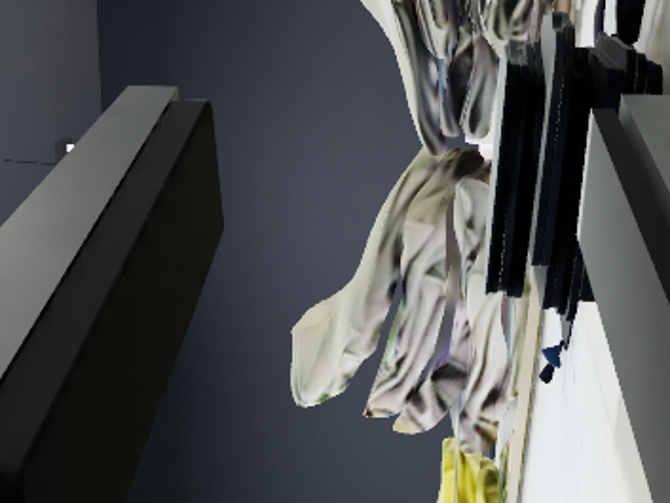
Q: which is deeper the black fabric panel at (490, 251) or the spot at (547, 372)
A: spot at (547, 372)
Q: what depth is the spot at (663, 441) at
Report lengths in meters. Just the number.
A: 0.054
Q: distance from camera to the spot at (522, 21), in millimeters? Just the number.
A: 899
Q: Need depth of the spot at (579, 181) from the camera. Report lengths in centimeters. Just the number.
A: 42.3
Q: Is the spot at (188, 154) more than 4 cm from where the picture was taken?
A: yes
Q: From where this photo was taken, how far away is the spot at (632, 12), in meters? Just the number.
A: 0.492
